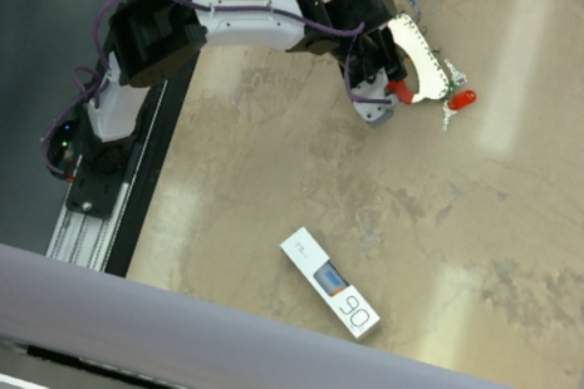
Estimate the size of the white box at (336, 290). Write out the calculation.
Real size ≈ 18.7 cm
Opposite edges: (290, 235), (370, 332)
Size in the image = sqrt((370 - 290)^2 + (332 - 235)^2) = 126 px
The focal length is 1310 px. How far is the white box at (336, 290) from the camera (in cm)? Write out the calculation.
Distance = focal length * real size / size in the image = 1310 * 18.7 / 126 = 194.4 cm
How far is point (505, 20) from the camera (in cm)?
209.0
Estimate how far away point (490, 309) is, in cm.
195.6
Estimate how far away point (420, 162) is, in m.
2.028
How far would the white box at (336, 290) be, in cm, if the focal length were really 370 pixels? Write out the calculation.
Distance = focal length * real size / size in the image = 370 * 18.7 / 126 = 54.9 cm
